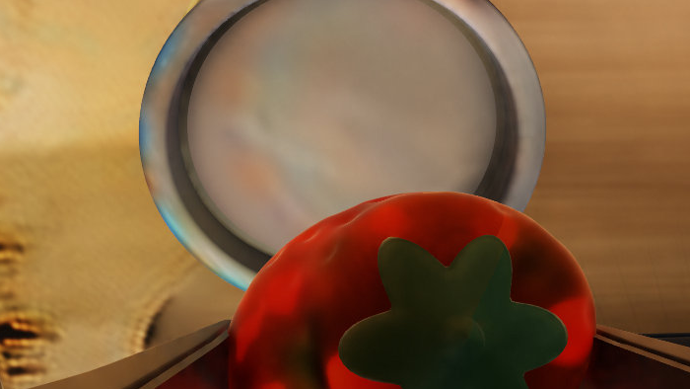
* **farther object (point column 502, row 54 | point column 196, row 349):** point column 502, row 54
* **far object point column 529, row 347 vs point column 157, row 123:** point column 157, row 123
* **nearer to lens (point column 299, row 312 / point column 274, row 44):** point column 299, row 312
